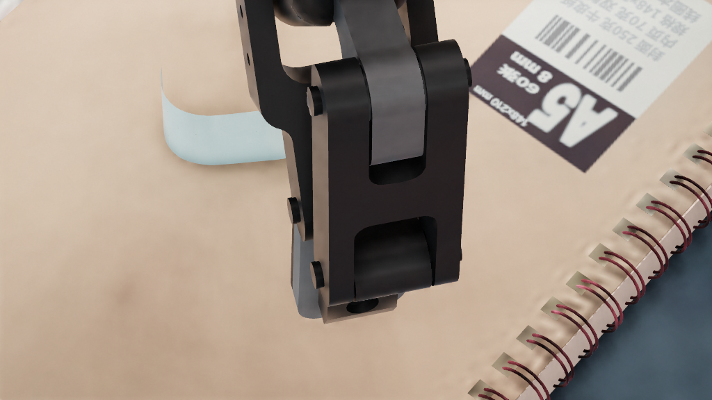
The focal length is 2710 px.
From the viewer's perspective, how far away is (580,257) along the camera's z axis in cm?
58.1

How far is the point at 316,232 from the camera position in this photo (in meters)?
0.481

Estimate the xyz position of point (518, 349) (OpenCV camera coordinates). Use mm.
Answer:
(34, 32, 569)

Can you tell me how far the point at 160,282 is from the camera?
575 mm

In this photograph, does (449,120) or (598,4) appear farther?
(598,4)

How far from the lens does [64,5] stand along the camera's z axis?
61.2 centimetres

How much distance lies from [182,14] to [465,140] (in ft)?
0.556

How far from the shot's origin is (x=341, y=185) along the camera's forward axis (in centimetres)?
45.7

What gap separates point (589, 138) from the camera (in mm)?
598

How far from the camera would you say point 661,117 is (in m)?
0.601

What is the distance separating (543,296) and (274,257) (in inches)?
2.28

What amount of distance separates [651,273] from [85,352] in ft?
0.409

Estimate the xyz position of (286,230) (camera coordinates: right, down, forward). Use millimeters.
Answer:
(-15, 7, 583)

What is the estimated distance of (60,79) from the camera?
1.974ft

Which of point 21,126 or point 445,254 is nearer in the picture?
point 445,254

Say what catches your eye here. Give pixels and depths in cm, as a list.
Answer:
- curled strip [241, 141]: 58.4 cm

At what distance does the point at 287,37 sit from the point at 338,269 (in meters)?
0.144

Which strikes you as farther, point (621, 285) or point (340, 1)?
point (621, 285)
